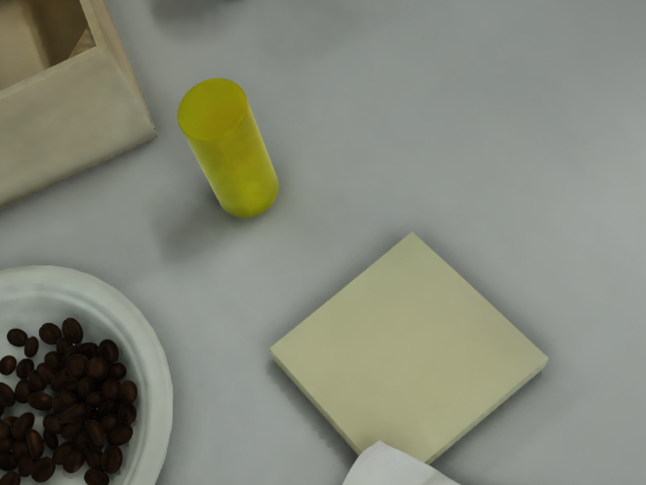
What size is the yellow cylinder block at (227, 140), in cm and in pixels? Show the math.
Physical size ≈ 6.4 cm
Edge pixels: (198, 83), (263, 211)
Apparent size = √((263 - 198)² + (211 - 83)²) = 144 px
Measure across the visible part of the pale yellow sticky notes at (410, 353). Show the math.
Physical size ≈ 7.7 cm
Edge pixels: (329, 422), (480, 295)
Apparent size = √((480 - 329)² + (422 - 295)²) = 197 px
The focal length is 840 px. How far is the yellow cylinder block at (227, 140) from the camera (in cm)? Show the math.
Depth = focal length × physical size / apparent size = 840 × 6.4 / 144 = 37.3 cm
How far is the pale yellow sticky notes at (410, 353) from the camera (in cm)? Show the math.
Depth = focal length × physical size / apparent size = 840 × 7.7 / 197 = 32.8 cm
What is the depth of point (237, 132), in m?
0.326
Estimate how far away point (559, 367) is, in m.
0.323
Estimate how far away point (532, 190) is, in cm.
35.2
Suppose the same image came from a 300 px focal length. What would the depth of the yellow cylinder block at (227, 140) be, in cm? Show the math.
Depth = focal length × physical size / apparent size = 300 × 6.4 / 144 = 13.3 cm
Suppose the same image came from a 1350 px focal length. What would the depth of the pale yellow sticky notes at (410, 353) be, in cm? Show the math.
Depth = focal length × physical size / apparent size = 1350 × 7.7 / 197 = 52.8 cm
